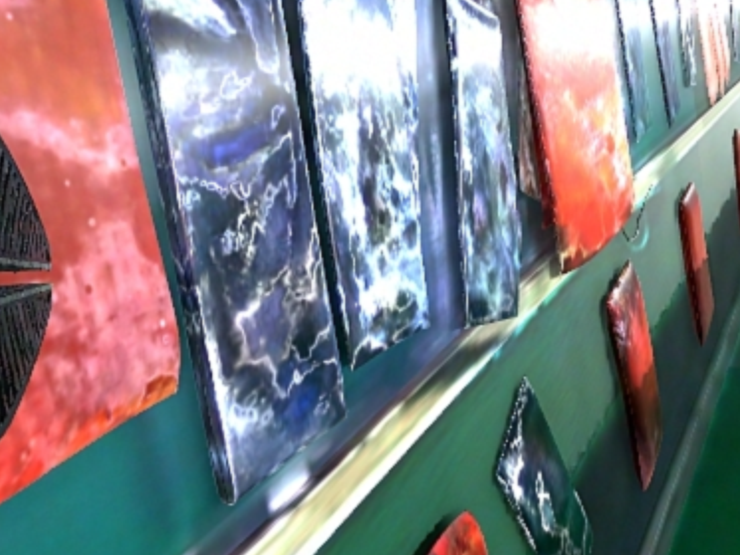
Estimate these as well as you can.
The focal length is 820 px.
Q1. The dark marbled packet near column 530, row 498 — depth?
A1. Approx. 562 millimetres.

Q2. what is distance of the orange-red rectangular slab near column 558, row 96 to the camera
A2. Approx. 592 millimetres.

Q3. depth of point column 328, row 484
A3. Approx. 352 millimetres.

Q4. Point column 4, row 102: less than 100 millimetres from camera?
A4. No.

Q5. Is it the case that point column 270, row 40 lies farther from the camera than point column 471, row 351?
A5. No.

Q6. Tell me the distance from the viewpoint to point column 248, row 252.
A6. Approx. 307 millimetres.

